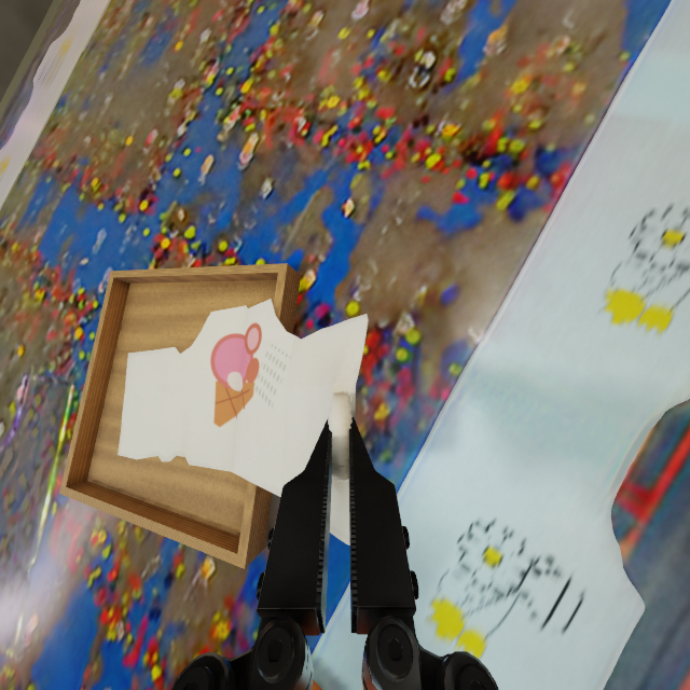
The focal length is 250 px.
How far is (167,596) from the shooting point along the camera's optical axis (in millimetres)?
229

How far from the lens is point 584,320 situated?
0.166 meters

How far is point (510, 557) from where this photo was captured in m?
0.159

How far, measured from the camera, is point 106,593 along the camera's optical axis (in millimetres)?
250

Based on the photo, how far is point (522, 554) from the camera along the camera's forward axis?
158 mm

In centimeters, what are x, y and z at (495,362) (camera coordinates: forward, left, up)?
(17.8, -10.8, -1.3)

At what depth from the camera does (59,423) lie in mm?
309

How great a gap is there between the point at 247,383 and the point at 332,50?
1.188 feet

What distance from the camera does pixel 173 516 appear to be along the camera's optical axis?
0.735ft

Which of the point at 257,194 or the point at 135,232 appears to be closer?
the point at 257,194

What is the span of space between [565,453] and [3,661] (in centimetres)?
60.5

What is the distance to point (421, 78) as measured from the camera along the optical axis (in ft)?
0.758

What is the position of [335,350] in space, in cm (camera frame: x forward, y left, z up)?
(13.7, 0.5, -0.3)

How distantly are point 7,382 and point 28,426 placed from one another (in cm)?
9.2

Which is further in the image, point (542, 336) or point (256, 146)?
point (256, 146)

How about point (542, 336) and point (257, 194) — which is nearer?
point (542, 336)

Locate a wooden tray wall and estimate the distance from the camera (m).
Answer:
(221, 272), 0.235 m

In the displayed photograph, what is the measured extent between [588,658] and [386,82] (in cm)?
45.6
